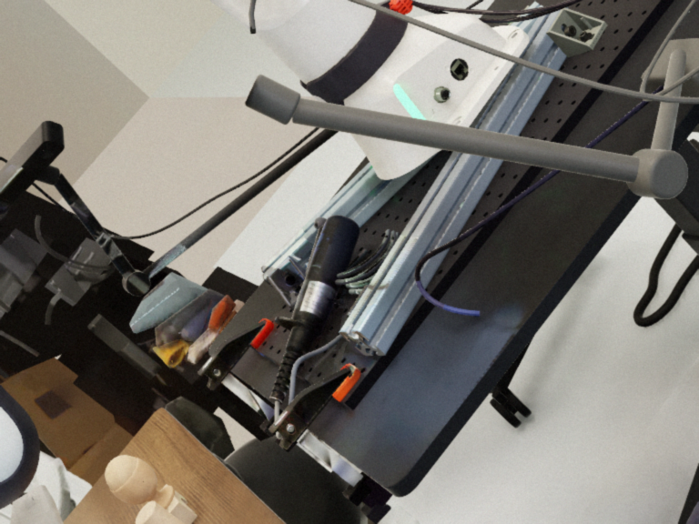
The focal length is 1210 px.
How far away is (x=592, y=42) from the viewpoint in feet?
4.300

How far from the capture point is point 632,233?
96.24 inches

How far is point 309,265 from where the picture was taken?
1.352 meters

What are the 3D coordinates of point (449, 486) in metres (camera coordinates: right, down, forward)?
(0.190, 0.428, 2.312)

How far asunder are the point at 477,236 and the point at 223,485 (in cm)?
40.3

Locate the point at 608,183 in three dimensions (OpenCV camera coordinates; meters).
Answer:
(0.240, -0.073, 1.125)

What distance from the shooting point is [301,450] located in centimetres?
253.5

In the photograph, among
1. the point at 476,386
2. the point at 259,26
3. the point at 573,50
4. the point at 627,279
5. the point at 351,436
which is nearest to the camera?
the point at 476,386

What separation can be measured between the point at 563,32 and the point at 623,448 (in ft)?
3.013

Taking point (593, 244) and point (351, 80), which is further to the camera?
point (351, 80)

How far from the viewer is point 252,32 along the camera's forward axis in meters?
0.922

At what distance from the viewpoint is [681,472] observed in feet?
6.199

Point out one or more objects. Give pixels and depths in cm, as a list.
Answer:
- cable [417,278]: 113.6 cm

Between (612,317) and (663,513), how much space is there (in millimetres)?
523

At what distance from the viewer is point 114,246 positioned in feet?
5.588

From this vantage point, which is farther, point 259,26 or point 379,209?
point 379,209

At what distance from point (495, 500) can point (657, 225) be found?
2.130ft

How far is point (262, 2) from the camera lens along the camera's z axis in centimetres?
123.8
